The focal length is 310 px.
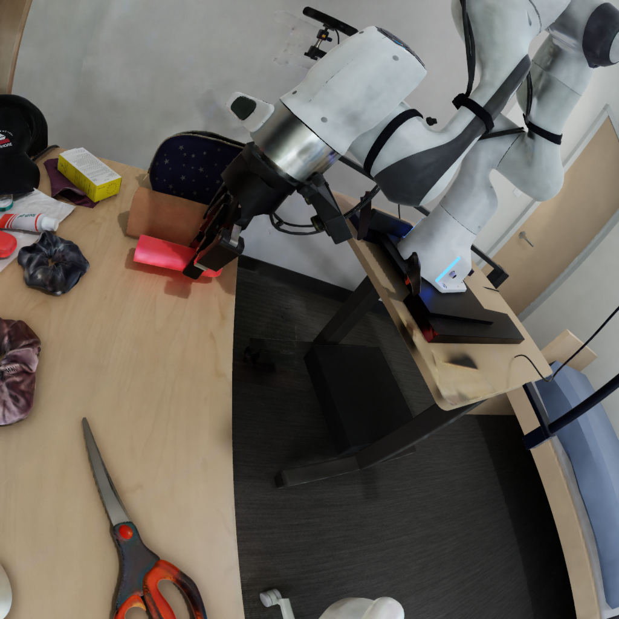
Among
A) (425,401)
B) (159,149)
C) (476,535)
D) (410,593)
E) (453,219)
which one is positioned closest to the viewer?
(159,149)

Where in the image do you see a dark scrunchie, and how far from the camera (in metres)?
(65, 258), 0.291 metres

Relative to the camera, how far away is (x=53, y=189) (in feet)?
1.15

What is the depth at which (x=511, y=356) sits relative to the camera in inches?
28.56

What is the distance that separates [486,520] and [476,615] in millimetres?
555

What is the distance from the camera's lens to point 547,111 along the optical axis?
0.35 metres

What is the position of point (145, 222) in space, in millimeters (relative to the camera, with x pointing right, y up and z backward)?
(-225, 120, -379)

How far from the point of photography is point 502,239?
168.3 centimetres

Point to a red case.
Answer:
(178,260)

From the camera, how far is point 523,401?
145.0cm

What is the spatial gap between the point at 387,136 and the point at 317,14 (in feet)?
2.33

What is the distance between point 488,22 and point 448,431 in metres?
1.85

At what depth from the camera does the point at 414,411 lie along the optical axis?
1.59 metres

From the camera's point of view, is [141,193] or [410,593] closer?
[141,193]

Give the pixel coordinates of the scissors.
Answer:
(134, 585)

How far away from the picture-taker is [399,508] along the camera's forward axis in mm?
1125

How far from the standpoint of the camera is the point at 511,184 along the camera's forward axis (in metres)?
1.42

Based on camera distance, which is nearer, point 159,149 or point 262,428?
point 159,149

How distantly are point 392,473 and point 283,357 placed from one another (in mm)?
730

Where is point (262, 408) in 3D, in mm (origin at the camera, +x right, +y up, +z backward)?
(-182, -387, -1173)
